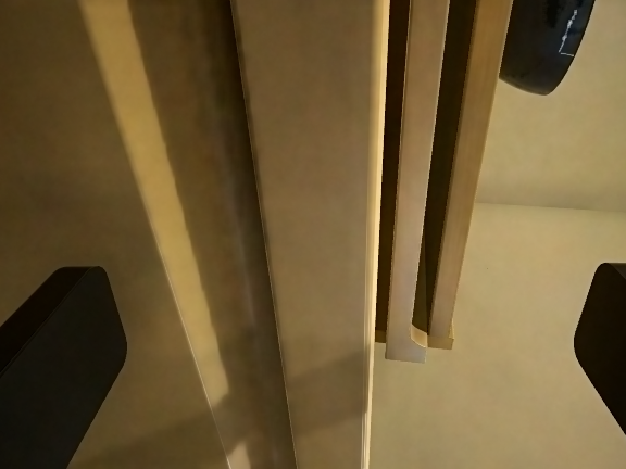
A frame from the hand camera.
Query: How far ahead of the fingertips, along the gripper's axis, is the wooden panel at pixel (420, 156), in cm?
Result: 20.3cm
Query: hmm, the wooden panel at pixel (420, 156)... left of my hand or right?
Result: right
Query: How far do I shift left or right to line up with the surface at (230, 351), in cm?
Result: 3.2cm to the left
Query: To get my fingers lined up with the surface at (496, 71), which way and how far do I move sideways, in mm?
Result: 97mm to the right
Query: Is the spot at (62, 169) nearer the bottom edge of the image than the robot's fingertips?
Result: no
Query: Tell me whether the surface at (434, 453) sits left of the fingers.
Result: no
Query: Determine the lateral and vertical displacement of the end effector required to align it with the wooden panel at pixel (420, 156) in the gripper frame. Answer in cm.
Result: 5.2cm to the right; 4.4cm down
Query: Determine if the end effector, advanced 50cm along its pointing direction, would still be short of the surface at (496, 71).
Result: no
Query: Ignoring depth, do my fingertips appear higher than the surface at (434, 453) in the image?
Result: yes
